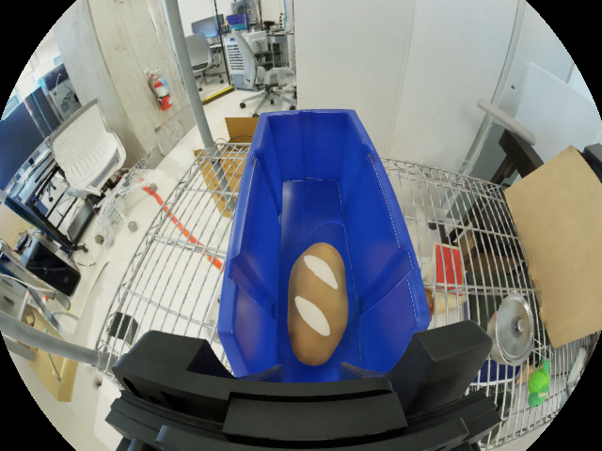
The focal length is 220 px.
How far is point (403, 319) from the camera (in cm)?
13.3
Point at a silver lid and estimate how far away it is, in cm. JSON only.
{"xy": [515, 319], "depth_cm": 17.9}
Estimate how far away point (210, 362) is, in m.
0.043
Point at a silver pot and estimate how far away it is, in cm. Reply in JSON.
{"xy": [492, 322], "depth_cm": 20.1}
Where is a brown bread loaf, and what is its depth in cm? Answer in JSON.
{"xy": [317, 336], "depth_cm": 19.2}
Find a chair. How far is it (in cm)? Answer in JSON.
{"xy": [94, 160], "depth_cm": 90.2}
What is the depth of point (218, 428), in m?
0.026
